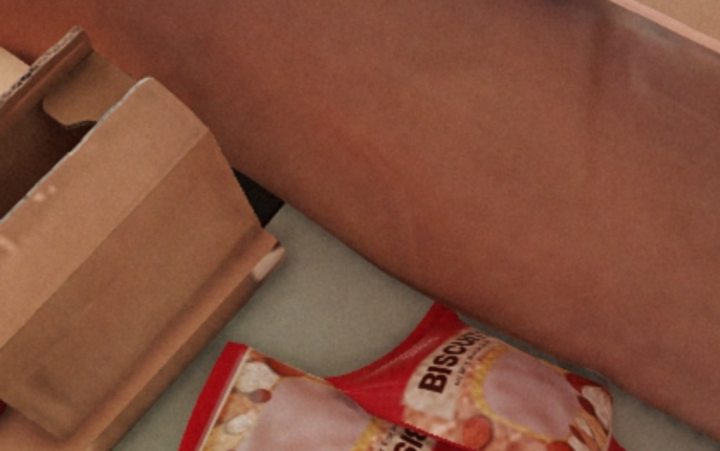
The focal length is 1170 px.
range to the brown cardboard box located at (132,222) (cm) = 73.9
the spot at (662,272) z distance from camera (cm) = 61.2
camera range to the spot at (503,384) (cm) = 76.3
